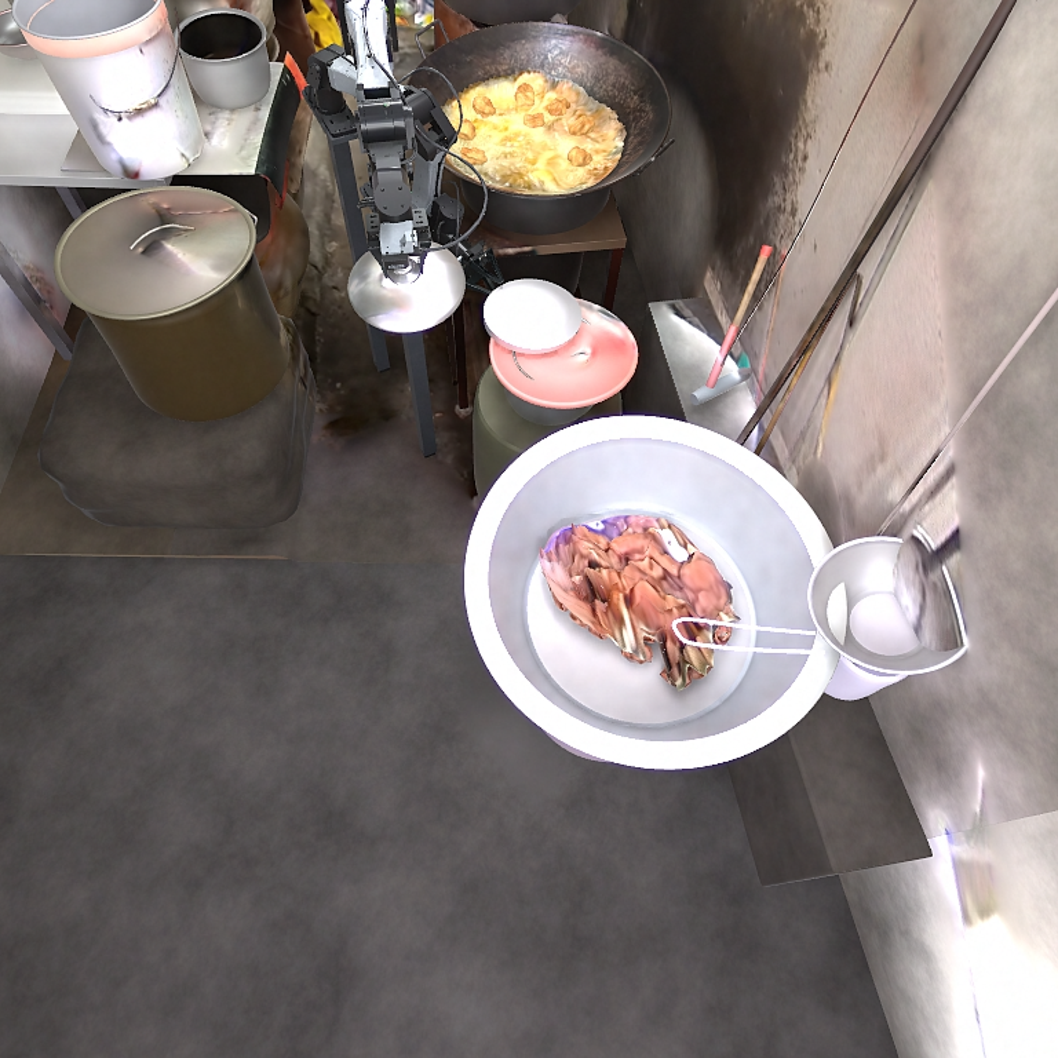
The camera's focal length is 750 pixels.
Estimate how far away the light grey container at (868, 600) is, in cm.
137.4
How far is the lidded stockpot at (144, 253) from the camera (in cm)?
165.2
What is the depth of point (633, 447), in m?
1.643
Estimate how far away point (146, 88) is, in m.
1.691
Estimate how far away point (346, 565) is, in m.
2.211
